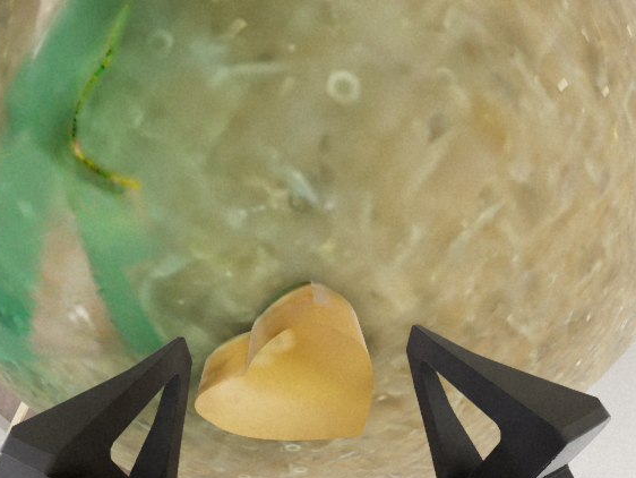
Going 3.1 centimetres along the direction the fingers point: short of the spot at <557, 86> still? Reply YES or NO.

NO

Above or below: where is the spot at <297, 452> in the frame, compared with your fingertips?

In the frame, the spot at <297, 452> is below the fingertips.

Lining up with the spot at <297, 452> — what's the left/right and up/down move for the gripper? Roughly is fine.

Roughly 0 centimetres left and 12 centimetres down.

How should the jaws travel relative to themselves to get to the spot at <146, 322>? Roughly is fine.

7 centimetres left, 0 centimetres up and 1 centimetre forward, relative to the hand.

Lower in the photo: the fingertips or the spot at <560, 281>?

In the photo, the fingertips appear lower than the spot at <560, 281>.

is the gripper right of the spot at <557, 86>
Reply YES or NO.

NO

